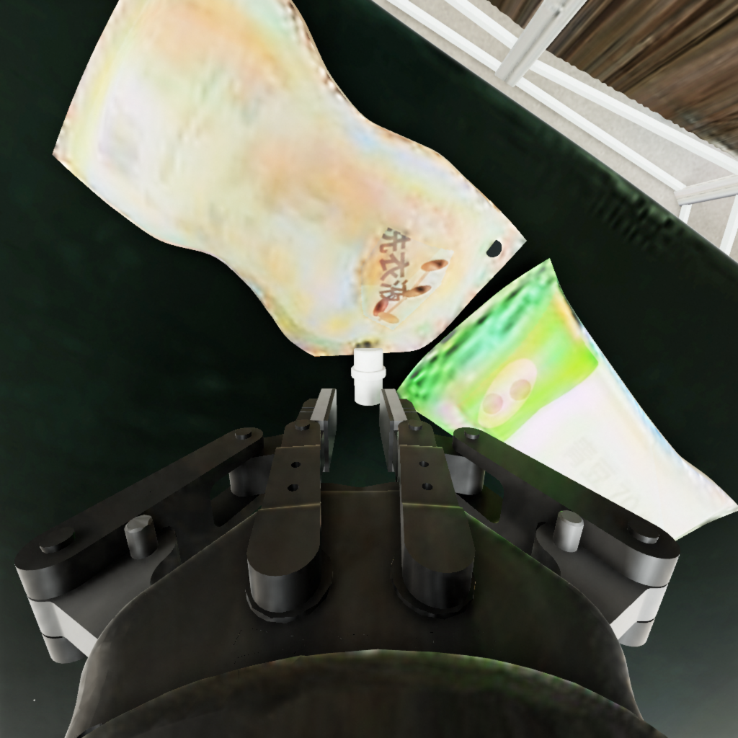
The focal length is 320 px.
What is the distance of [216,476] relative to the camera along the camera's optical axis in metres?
0.088

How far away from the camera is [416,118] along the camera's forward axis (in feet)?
0.475

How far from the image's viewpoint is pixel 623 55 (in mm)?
563

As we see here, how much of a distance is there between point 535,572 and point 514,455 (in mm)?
41

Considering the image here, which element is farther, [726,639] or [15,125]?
[726,639]

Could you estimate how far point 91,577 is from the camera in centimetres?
6.3

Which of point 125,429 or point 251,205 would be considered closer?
point 251,205

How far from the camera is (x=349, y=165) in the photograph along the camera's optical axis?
0.130m

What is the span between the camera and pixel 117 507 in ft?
0.236

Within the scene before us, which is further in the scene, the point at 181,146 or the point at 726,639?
the point at 726,639

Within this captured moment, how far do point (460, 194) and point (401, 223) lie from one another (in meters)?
0.030

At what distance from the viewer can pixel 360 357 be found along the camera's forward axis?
0.162 metres

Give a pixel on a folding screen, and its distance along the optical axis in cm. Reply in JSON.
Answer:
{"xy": [677, 70], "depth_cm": 54.4}

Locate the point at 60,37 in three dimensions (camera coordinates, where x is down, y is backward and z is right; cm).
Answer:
(-13.9, -13.4, -12.9)

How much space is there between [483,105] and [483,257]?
66 millimetres

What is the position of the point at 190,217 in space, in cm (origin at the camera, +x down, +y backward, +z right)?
(-6.6, -14.0, -7.8)

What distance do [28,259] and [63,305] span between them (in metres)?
0.025

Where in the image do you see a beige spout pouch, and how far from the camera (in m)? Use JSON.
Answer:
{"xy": [247, 114], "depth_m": 0.123}

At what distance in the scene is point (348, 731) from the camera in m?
0.019
